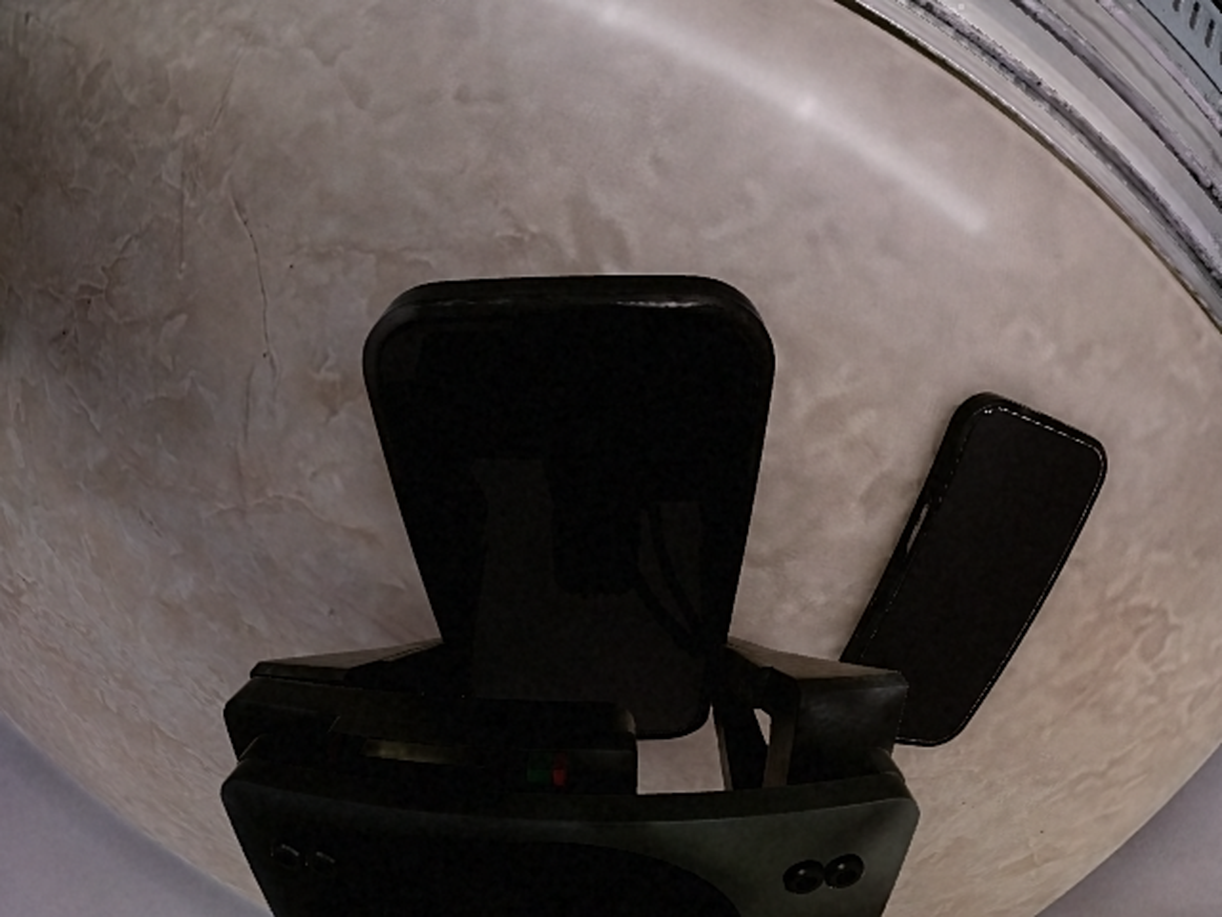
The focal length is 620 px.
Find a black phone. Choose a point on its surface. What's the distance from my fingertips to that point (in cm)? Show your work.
Where the fingertips would meet: pixel (585, 664), depth ~ 17.2 cm
Black phone: pixel (518, 430), depth ~ 11.6 cm
Forward = object depth - fingertip depth = 11.6 - 17.2 = -5.6 cm
Right of the fingertips ~ -1.0 cm
Down from the fingertips ~ -6.5 cm
Straight-line distance = sqrt(forward**2 + right**2 + down**2) = sqrt((-5.6)**2 + (-1.0)**2 + (-6.5)**2) = 8.6 cm
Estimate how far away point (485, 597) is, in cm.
14.6
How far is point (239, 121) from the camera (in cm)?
17.8
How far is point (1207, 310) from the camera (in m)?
0.168
